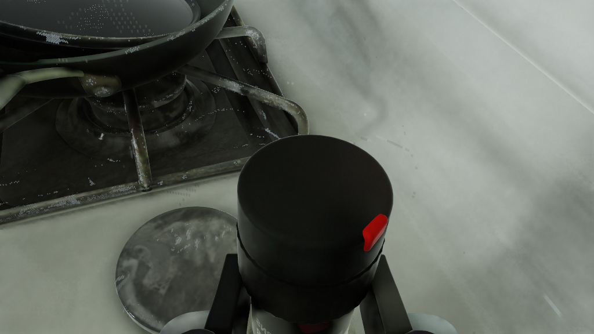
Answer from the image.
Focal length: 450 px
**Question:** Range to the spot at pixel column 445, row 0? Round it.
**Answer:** 27 centimetres, roughly.

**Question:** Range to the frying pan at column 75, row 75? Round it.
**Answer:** 22 centimetres, roughly.

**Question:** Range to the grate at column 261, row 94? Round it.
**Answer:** 29 centimetres, roughly.

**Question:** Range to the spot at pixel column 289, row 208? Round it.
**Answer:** 11 centimetres, roughly.

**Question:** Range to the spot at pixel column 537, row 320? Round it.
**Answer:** 22 centimetres, roughly.

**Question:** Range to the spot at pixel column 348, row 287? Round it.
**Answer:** 11 centimetres, roughly.

